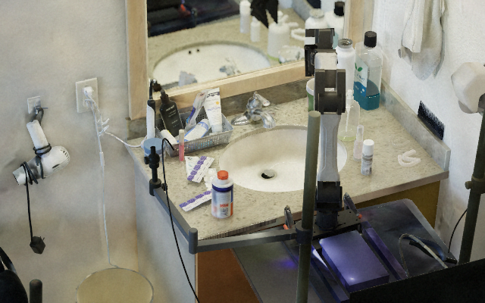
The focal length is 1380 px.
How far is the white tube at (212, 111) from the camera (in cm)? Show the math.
Physical span ≈ 11.5 cm
Opposite edges: (211, 90), (214, 124)
Span in pixels = √((214 − 211)² + (124 − 90)²) = 34 px
Distance = focal length × physical span / span in pixels = 1380 × 11.5 / 34 = 466.8 cm
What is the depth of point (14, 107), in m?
4.249
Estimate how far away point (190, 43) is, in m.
4.390
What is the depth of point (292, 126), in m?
4.572
